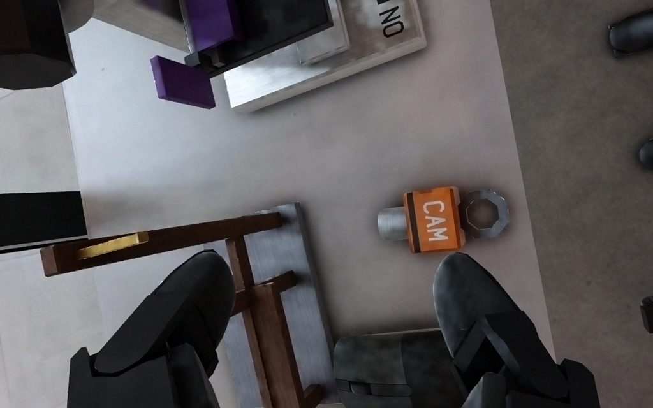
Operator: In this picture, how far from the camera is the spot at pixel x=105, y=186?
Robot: Approx. 16.9 inches
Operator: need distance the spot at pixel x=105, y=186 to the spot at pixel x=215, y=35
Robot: Approx. 10.0 inches
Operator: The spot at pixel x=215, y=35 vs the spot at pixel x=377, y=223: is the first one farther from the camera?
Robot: No
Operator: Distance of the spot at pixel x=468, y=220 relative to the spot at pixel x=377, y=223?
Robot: Approx. 2.5 inches
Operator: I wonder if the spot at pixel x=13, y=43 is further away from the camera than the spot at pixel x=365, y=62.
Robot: No
